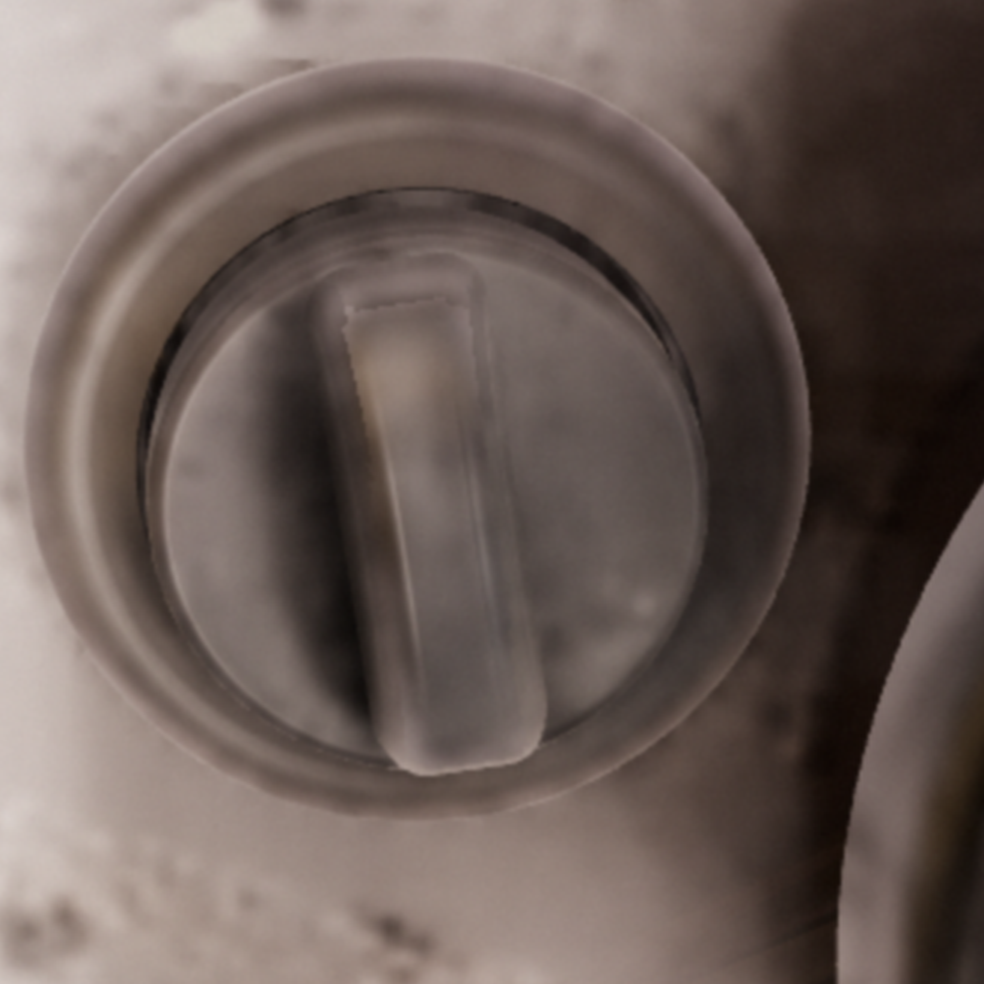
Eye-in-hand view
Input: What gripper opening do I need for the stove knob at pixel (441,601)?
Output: I'd estimate 1.5 inches.
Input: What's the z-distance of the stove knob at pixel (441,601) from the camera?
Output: About 4.5 inches.
